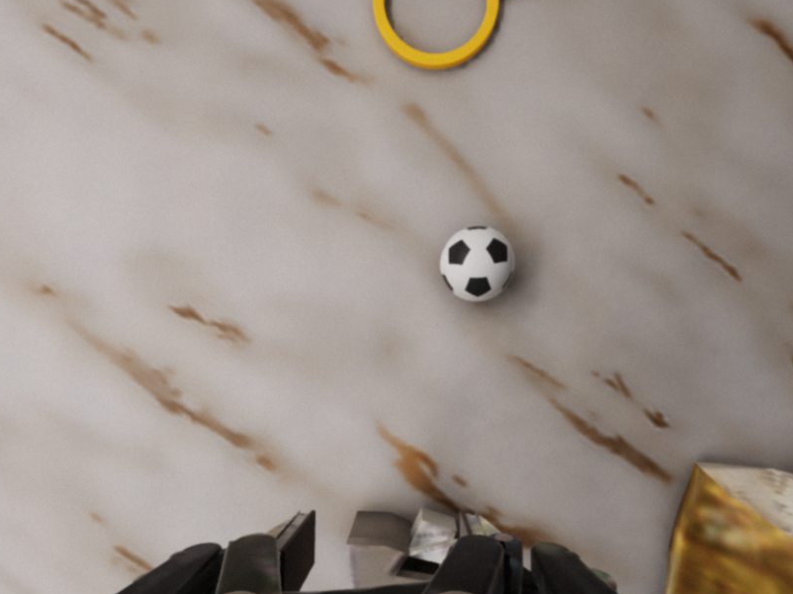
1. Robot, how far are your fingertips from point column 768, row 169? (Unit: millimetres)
252
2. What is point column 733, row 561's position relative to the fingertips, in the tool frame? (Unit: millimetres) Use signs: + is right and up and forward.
154, -23, 24
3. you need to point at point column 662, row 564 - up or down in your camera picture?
down
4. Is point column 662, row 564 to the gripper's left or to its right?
right
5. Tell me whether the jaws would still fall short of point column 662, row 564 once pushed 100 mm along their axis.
nope
